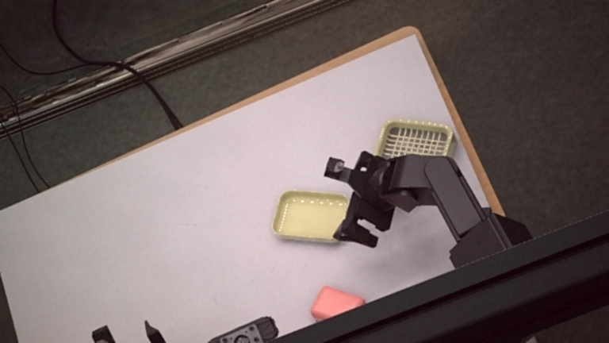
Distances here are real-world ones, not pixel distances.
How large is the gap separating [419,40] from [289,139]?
0.282 metres

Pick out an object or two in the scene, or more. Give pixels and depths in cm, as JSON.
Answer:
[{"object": "soap dish", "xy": [380, 148], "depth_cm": 343.9}]

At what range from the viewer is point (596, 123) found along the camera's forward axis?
4156 mm

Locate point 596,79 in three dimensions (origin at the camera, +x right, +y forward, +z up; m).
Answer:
(0.582, 4.208, 0.182)

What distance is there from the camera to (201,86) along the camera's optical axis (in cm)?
446.5

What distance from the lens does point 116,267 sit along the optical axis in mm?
3496

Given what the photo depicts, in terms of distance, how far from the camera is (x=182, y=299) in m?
3.429

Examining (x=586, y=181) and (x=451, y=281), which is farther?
(x=586, y=181)

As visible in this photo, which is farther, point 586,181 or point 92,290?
point 586,181

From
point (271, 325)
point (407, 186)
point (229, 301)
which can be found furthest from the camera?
point (229, 301)

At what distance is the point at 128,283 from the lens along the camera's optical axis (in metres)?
3.473

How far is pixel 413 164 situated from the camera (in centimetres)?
321.0

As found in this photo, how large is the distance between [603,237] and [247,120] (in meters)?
2.093

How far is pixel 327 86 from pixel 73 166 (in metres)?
1.036

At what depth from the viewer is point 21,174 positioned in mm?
4476

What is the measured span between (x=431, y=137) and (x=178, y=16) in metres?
1.252

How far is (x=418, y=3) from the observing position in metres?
4.424

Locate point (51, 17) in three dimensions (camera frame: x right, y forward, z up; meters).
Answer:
(-0.561, 4.676, 0.339)
